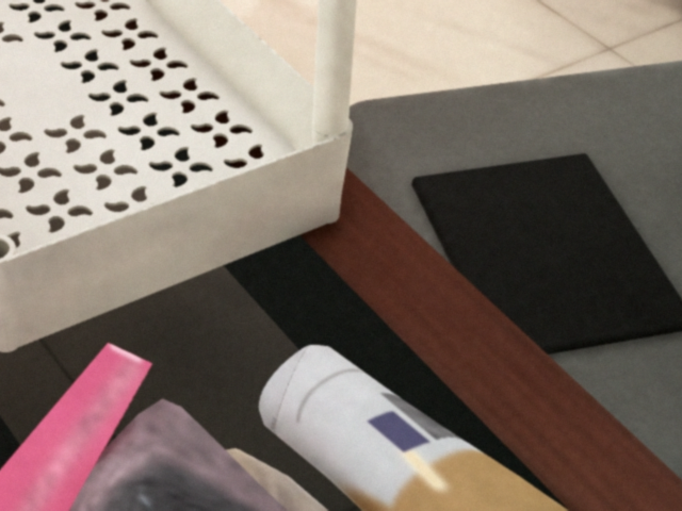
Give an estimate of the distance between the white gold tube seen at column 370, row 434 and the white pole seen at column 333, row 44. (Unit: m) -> ~0.176 meters
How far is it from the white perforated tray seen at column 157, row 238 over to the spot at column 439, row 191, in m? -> ~0.493 meters
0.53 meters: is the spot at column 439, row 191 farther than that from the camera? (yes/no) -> yes
